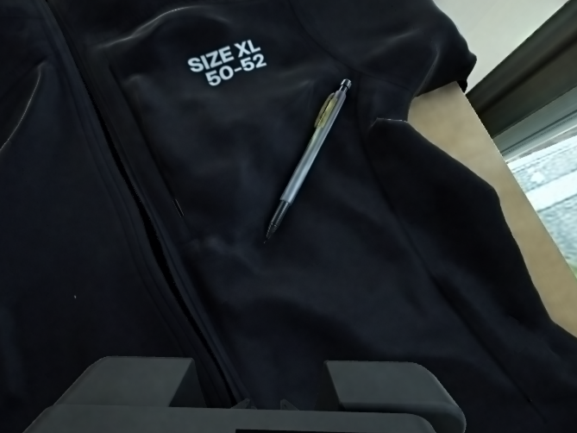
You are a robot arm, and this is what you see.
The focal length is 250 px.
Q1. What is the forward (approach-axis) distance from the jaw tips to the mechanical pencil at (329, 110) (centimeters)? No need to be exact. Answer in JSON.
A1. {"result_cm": 11}

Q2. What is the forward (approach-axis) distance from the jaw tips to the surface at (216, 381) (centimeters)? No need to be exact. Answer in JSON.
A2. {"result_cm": 2}

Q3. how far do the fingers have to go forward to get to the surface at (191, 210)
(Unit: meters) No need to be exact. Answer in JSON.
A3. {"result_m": 0.07}

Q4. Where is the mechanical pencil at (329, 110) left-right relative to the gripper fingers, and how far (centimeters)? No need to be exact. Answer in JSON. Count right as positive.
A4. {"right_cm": 5}

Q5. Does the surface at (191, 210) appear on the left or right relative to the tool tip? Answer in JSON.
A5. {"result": "left"}

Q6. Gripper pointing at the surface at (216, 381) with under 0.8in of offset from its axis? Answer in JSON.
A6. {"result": false}

